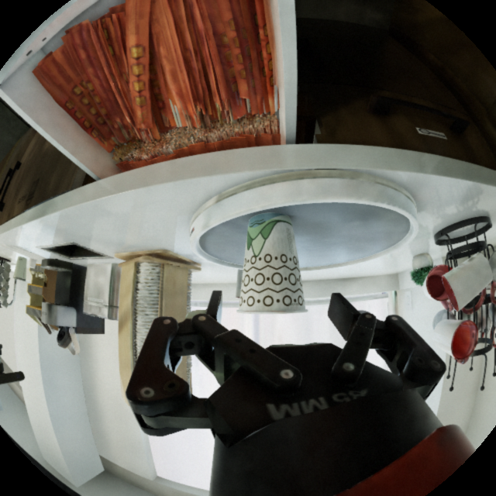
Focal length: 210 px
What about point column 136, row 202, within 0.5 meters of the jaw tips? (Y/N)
Y
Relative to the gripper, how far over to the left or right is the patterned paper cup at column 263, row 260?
Left by 0.002 meters
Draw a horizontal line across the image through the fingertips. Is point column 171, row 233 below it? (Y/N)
N
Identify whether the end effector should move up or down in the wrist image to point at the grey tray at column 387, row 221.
Up
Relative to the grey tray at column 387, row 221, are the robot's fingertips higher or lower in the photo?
Lower
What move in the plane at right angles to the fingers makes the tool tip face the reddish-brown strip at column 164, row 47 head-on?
Left by 0.118 meters, up by 0.272 meters
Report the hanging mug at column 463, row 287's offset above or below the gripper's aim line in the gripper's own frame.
Down by 0.052 meters
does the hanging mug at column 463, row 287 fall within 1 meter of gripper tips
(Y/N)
Y
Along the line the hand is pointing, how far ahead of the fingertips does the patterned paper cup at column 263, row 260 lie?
0.074 meters
